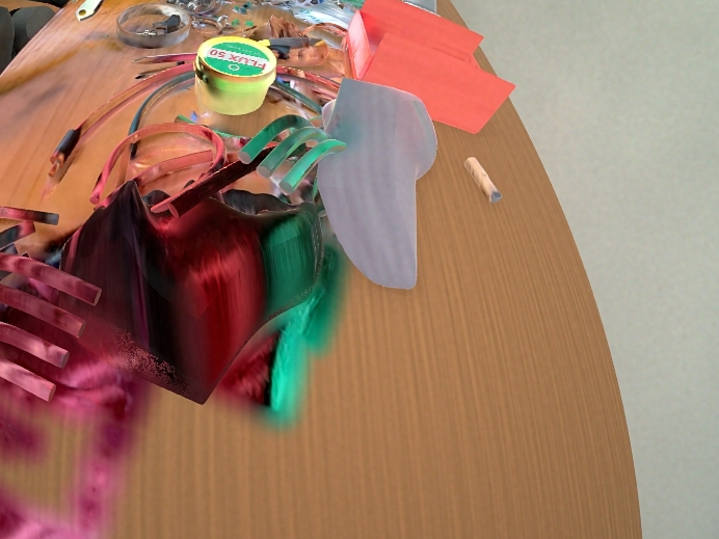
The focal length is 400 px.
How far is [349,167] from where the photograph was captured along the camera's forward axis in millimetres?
266

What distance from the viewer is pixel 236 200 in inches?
10.63

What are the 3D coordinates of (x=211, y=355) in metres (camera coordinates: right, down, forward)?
(-0.084, 0.049, 0.212)

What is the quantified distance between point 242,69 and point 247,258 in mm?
175

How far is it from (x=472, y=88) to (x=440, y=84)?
39mm

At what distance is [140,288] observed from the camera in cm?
20.6

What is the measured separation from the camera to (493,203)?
0.402 m

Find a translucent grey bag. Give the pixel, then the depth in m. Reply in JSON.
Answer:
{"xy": [370, 227], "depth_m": 0.267}

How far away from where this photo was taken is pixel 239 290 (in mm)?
229

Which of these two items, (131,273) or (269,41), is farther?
(269,41)

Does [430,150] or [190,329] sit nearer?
[190,329]

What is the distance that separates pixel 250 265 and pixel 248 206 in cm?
5.8

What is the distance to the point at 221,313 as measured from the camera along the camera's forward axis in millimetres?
219

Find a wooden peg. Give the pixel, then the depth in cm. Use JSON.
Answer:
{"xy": [489, 190], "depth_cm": 39.5}

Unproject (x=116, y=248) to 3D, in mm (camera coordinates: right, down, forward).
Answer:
(-143, -13, 206)

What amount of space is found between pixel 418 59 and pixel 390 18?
0.379 feet

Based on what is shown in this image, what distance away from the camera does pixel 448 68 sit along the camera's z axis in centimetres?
37.2

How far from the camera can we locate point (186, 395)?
7.98 inches

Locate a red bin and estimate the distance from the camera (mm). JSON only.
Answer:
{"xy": [467, 103], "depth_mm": 416}

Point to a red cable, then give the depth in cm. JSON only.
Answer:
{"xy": [71, 139], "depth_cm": 23.2}

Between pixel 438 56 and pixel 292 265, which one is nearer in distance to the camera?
pixel 292 265
